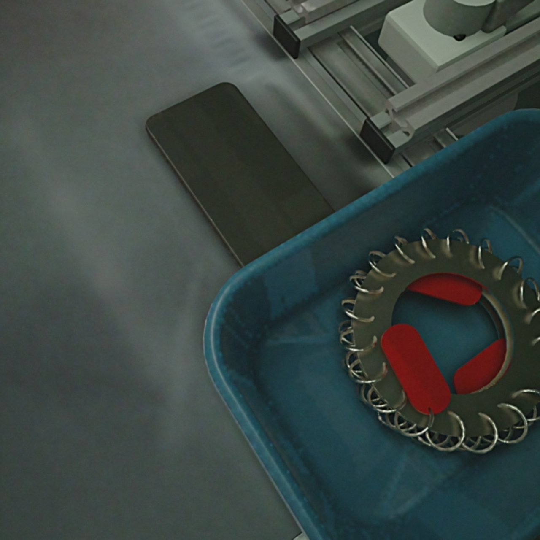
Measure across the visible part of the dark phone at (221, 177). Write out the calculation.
Actual size ≈ 7.4 cm
Endpoints: (191, 199), (278, 139)
Size in pixels = √((278 − 191)² + (199 − 139)²) = 106 px
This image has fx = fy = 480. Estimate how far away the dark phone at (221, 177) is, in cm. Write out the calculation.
Distance from the camera = focal length × actual size / size in pixels = 480 × 7.4 / 106 = 33.5 cm
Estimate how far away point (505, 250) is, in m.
0.315
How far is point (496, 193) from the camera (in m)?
0.320
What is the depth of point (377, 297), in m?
0.266
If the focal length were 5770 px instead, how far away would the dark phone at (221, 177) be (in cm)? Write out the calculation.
Distance from the camera = focal length × actual size / size in pixels = 5770 × 7.4 / 106 = 402.8 cm
